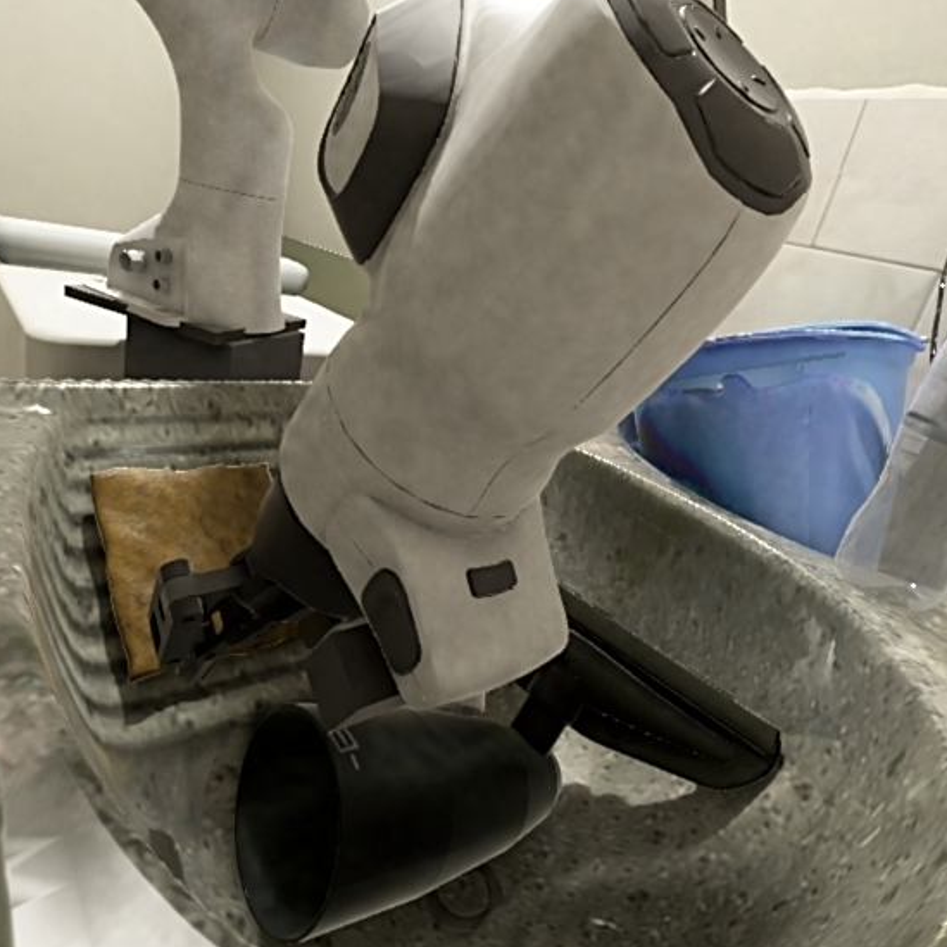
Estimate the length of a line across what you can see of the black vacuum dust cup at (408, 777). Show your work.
Actual span ~ 17.6 cm
Endpoints: (234, 844), (520, 736)
Span in the image = sqrt((520 - 234)**2 + (844 - 736)**2) = 306 px
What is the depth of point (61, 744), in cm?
19.8
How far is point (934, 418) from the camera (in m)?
0.390
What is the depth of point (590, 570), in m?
0.567
